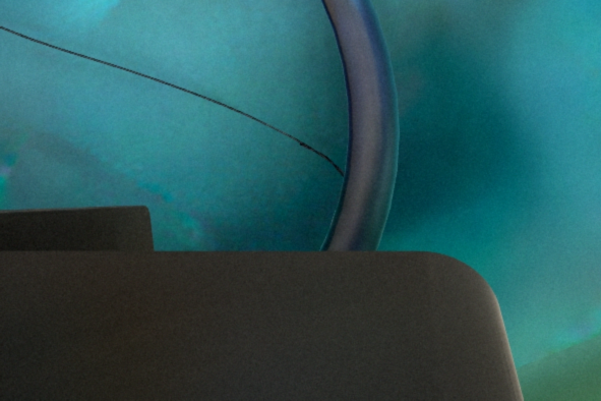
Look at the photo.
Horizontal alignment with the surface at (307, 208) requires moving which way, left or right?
left
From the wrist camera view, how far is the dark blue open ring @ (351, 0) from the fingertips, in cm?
8.1
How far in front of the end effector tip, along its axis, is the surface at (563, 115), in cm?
11.2
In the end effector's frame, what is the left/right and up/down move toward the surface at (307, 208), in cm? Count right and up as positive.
(-2.5, -3.9)
